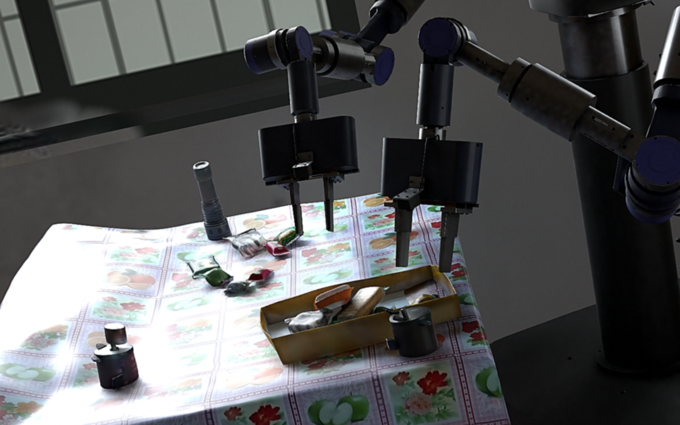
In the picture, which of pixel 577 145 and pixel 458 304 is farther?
pixel 577 145

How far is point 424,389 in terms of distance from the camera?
204.1 cm

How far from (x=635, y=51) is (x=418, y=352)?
76.4 centimetres

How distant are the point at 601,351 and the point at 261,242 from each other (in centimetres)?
69.8

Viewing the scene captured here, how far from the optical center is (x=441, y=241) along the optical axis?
192.3 cm

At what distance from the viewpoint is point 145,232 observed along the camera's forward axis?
9.427 feet

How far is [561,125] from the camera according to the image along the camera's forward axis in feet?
6.219

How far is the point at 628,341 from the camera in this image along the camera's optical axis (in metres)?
2.641

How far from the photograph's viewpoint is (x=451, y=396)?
2.042 m

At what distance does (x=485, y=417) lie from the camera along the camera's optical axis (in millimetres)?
2051

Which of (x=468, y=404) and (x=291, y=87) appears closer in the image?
(x=468, y=404)

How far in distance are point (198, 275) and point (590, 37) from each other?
836mm

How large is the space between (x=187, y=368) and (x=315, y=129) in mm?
432

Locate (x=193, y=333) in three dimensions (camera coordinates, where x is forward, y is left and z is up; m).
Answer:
(2.369, 0.247, -0.203)

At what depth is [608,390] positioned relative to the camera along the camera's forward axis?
2623mm

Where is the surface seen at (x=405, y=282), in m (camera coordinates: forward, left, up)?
(2.350, -0.109, -0.117)

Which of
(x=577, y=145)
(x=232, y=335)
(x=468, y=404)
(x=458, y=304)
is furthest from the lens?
(x=577, y=145)
